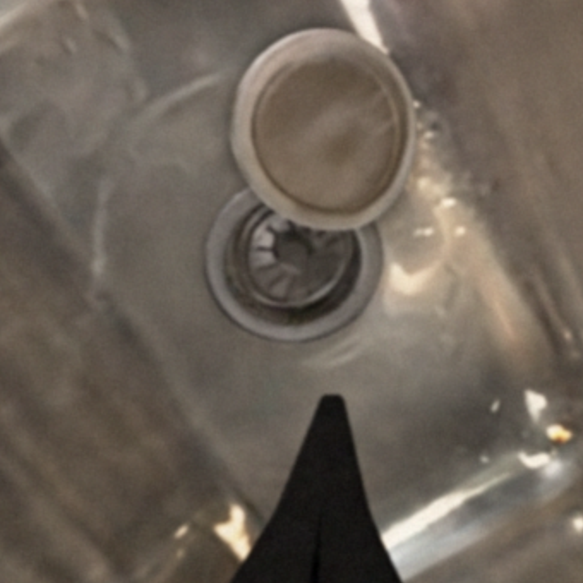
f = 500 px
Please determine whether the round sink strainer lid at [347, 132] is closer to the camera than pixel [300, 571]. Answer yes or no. No
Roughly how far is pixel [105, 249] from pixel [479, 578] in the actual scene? Around 27.6cm, point to point.
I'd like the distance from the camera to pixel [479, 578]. It's about 28.9cm away.
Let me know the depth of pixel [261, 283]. Its depth is about 30.1cm.
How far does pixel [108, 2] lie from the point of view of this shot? The camera is 23.8cm from pixel [108, 2].
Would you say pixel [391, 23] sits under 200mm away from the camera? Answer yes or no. No
